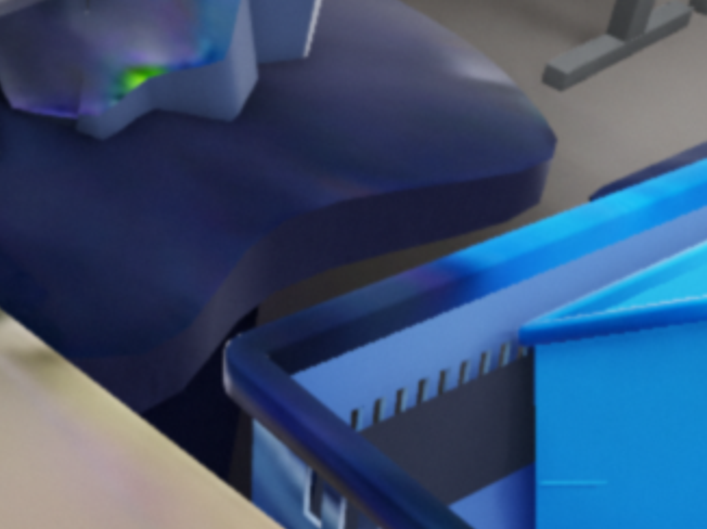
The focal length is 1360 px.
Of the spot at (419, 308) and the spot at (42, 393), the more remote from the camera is the spot at (419, 308).
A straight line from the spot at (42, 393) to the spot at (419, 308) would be eight inches long.
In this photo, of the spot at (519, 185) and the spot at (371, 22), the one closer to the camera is the spot at (519, 185).
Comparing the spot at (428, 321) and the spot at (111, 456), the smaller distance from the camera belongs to the spot at (111, 456).
